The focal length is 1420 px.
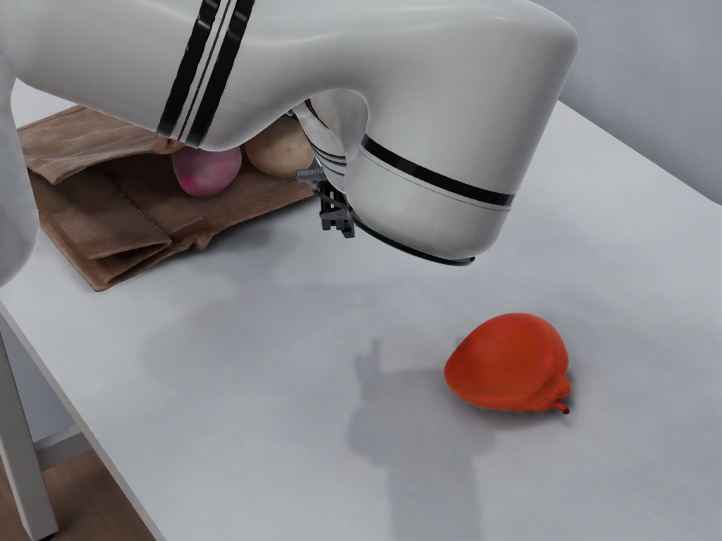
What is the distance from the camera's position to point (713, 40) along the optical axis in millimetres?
1228

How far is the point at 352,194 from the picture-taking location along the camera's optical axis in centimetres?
57.2

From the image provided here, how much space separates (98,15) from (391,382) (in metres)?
0.623

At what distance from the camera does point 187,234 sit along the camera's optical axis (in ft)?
4.146

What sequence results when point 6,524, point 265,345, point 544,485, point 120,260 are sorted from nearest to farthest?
point 544,485 → point 265,345 → point 120,260 → point 6,524

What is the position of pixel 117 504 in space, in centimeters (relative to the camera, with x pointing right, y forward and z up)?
(-35.0, 204.0, -33.6)

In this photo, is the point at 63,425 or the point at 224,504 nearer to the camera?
the point at 224,504

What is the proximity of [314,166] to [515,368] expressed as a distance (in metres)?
0.376

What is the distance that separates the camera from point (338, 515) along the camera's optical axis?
3.287ft

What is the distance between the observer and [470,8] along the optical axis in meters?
0.537

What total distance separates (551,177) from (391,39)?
2.592 feet

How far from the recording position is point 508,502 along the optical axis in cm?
100.0

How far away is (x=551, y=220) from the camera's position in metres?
1.260

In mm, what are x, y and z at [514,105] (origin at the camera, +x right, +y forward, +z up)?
(59, 547, 64)

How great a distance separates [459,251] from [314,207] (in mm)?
741

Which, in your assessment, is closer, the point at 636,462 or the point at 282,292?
the point at 636,462

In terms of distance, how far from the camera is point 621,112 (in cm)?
138.1
